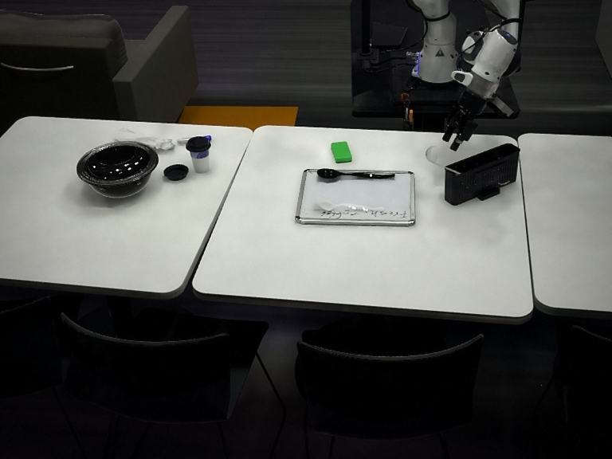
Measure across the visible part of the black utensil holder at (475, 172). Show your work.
Actual span ≈ 14.1 cm
Opposite edges: (475, 154), (491, 197)
Span in the image = sqrt((491 - 475)^2 + (197 - 154)^2) = 46 px
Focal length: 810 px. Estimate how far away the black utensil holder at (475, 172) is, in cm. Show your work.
Distance = focal length * actual span / span in the image = 810 * 14.1 / 46 = 248.3 cm
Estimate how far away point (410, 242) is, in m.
2.319
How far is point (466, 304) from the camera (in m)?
2.102
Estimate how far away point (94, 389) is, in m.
2.149
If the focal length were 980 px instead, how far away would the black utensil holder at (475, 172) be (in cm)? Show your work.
Distance = focal length * actual span / span in the image = 980 * 14.1 / 46 = 300.4 cm
